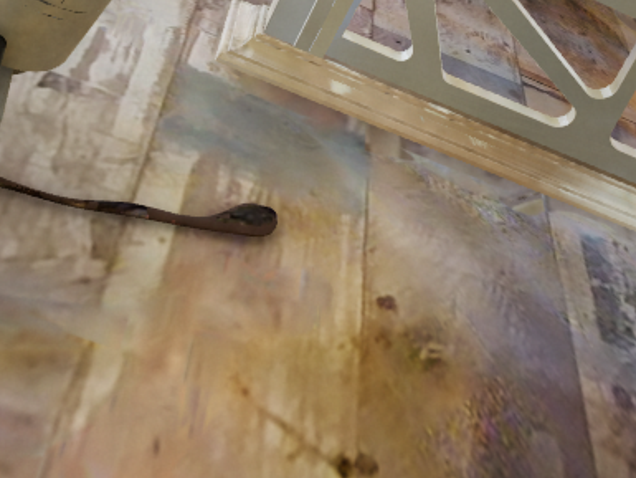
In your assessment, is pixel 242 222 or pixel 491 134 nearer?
pixel 242 222

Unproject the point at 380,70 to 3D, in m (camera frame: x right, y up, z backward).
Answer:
(0.055, 0.148, -0.800)

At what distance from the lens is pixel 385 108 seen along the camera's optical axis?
79.6 cm

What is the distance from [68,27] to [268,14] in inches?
14.37

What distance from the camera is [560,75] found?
79.4 cm

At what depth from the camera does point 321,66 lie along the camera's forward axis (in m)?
0.781

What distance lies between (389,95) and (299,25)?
9.9 cm

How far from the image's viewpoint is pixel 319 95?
2.547ft

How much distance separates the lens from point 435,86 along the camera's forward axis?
80.9cm

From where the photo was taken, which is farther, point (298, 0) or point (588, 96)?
point (588, 96)

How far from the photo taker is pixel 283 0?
0.754 m

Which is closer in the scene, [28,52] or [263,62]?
[28,52]

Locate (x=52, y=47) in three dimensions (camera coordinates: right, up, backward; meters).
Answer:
(-0.136, 0.098, -0.453)

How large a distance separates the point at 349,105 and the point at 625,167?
0.270m

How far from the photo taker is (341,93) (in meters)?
0.784

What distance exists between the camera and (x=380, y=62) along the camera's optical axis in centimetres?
79.4

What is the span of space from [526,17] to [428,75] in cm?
9.4
